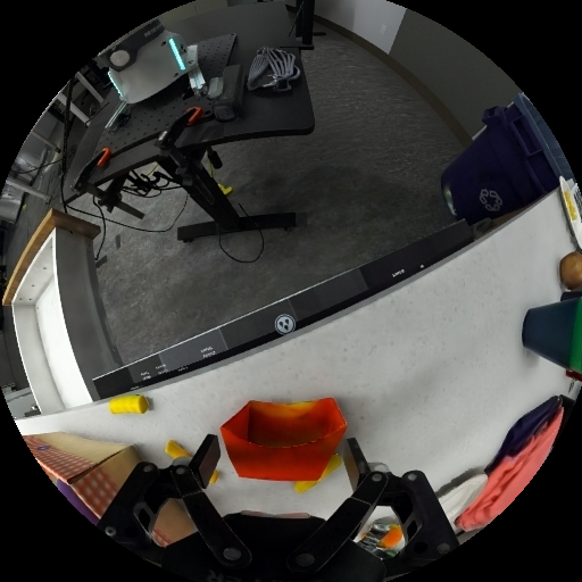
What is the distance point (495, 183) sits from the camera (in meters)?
0.590

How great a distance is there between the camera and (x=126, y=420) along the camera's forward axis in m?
0.136

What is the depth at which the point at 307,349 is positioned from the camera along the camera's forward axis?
5.46 inches

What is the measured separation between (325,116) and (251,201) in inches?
31.86

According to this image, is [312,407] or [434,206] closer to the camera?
[312,407]

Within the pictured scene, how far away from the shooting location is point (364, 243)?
1.018 meters

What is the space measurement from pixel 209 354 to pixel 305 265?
85.0 centimetres

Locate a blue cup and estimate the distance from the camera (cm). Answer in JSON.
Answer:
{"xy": [526, 325], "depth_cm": 13.1}

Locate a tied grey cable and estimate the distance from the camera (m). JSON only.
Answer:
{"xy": [287, 75], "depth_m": 0.221}

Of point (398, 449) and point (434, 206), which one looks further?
point (434, 206)

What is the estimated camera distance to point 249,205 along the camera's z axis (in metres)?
1.024

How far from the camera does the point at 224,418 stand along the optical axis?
0.137 m

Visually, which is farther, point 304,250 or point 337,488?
point 304,250

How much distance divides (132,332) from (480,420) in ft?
4.797

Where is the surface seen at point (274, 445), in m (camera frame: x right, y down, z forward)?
(-0.013, 0.121, 0.134)

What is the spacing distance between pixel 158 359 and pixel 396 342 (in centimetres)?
24.1

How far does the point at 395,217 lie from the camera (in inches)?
40.26

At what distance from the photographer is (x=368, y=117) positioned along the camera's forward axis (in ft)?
3.426

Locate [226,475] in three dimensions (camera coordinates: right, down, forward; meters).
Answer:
(-0.059, 0.171, 0.135)

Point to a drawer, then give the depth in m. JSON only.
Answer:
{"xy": [67, 363], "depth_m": 0.296}
